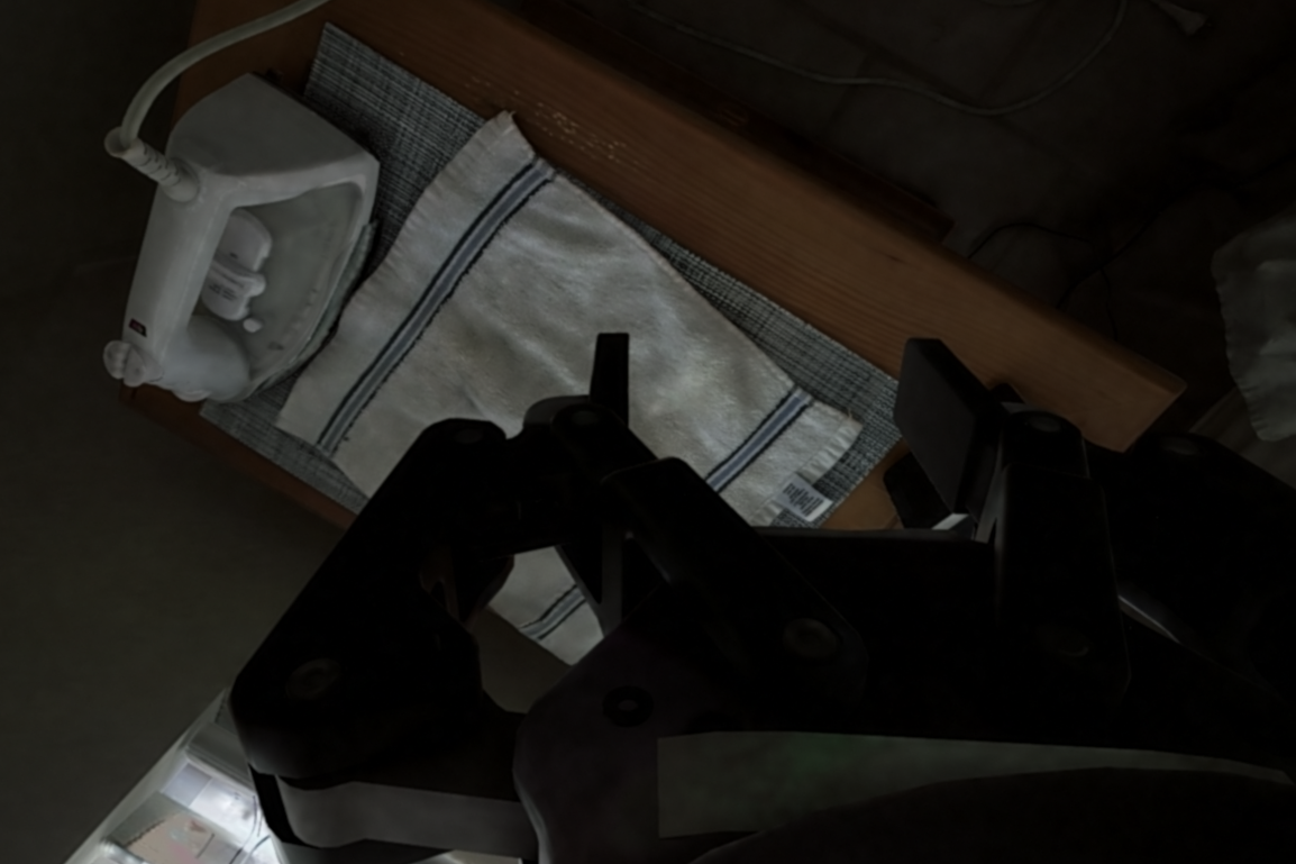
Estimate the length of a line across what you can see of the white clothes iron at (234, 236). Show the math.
Real size ≈ 13.7 cm
Endpoints: (144, 236), (381, 237)
Apparent size = √((381 − 144)² + (237 − 236)²) = 237 px
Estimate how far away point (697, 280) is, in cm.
45.9
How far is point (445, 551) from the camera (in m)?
0.099
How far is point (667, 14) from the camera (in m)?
0.978
